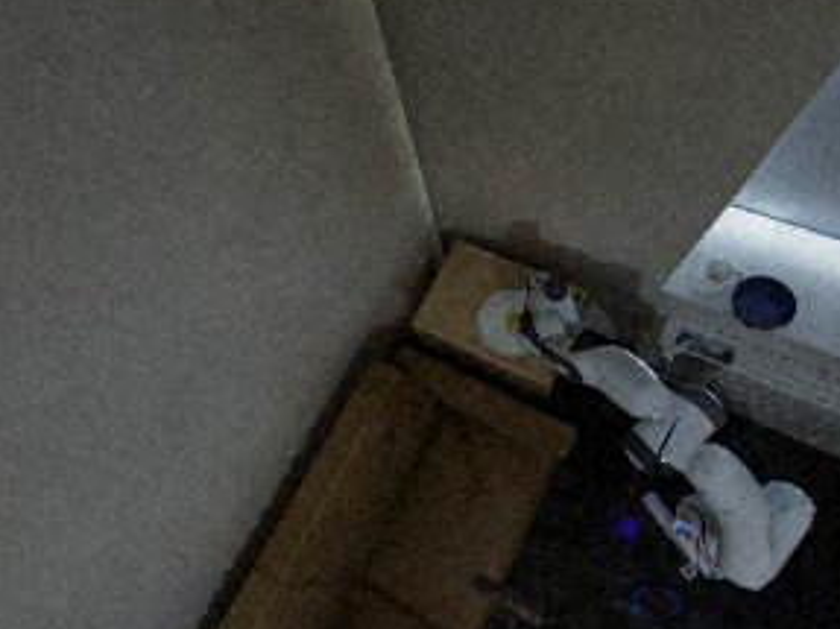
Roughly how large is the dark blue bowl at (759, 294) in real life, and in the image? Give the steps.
Real size: about 18.5 cm
Opposite edges: (763, 275), (763, 330)
Size in pixels = 330 - 275 = 55 px
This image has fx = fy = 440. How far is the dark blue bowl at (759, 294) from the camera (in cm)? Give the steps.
Distance from the camera = focal length * real size / size in pixels = 440 * 18.5 / 55 = 148.0 cm
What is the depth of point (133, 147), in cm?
71.2
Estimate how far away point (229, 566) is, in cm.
157.3
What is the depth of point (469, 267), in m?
1.72
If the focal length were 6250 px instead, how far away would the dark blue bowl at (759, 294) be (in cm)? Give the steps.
Distance from the camera = focal length * real size / size in pixels = 6250 * 18.5 / 55 = 2102.3 cm
